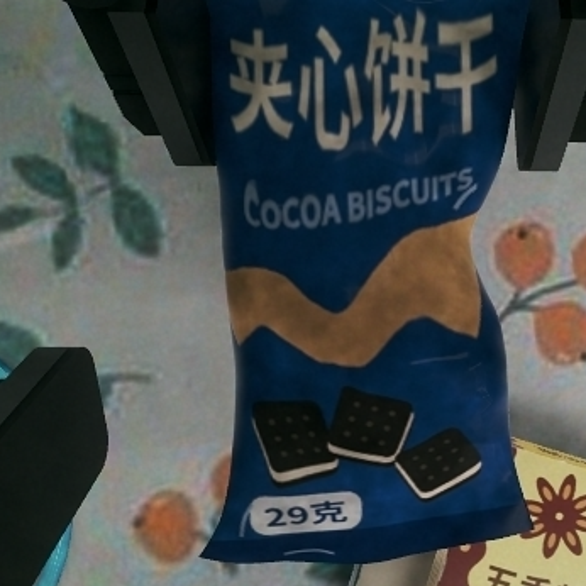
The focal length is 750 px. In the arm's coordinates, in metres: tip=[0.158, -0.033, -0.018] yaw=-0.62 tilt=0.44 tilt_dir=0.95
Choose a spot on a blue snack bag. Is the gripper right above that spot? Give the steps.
Blue snack bag: pixel (403, 161)
Spot straight below the gripper: (370, 372)
Gap right in the picture ≈ 0.007 m
Gap up in the picture ≈ 0.037 m
Picture right, in the arm's axes = (cos(yaw), sin(yaw)) = (cos(-0.62), sin(-0.62)) = (0.814, -0.581)
Picture up, in the arm's axes = (-sin(yaw), cos(yaw)) = (0.581, 0.814)
Move = gap right × picture right + gap up × picture up = 0.007 × (0.814, -0.581) + 0.037 × (0.581, 0.814) = (0.027, 0.026) m
Goal = tip + move = (0.158, -0.033) + (0.027, 0.026) = (0.185, -0.007) m
Length of the move = √(0.027² + 0.026²) = 0.037 m
Lined up (within 0.02 m)? 0.037 ≥ 0.02, so no
